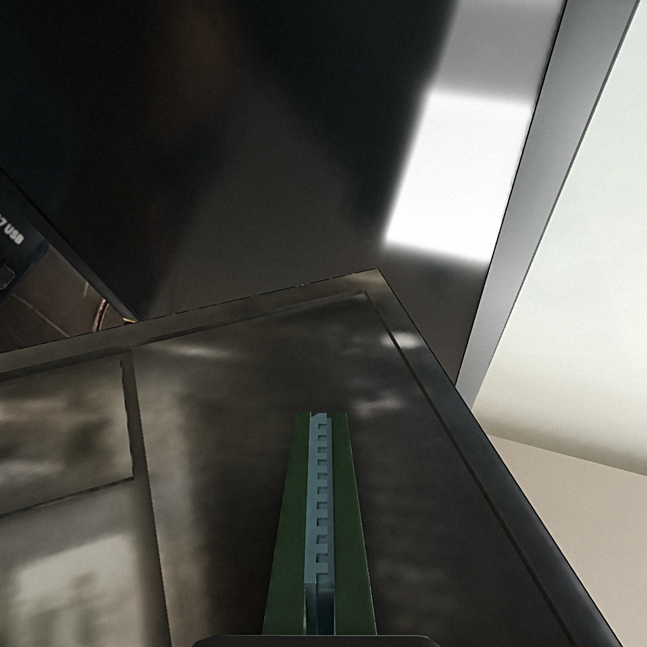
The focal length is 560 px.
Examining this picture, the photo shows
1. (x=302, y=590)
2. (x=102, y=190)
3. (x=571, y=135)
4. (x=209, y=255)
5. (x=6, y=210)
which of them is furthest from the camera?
(x=6, y=210)

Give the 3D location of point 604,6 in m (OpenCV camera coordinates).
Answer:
(0.069, -0.078, 0.137)

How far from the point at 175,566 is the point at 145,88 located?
0.175 metres

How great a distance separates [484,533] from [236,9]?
0.167 m

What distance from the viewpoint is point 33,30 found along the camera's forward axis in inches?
8.18

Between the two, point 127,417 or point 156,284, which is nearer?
point 127,417

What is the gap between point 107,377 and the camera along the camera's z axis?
173mm

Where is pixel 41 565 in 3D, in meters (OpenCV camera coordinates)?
(-0.068, 0.058, 0.134)

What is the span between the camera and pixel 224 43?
0.612 feet

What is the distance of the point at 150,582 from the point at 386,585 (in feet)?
0.181

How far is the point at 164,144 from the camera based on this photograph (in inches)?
9.75

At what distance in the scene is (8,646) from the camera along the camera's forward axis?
0.122 m

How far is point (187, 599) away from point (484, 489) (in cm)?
7.7

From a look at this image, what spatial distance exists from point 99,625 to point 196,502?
3.3 centimetres

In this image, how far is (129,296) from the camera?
0.445 meters

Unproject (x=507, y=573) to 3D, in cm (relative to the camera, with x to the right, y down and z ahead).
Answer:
(4.3, 5.8, 13.0)

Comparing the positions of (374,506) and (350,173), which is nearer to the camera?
(374,506)

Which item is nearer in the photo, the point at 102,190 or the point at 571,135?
the point at 571,135

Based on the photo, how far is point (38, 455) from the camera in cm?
15.3

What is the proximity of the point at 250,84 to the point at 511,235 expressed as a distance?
11.7cm

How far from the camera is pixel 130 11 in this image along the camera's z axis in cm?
18.6

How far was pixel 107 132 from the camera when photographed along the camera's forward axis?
9.94 inches

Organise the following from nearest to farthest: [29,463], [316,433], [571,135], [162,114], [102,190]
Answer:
[316,433] < [29,463] < [571,135] < [162,114] < [102,190]
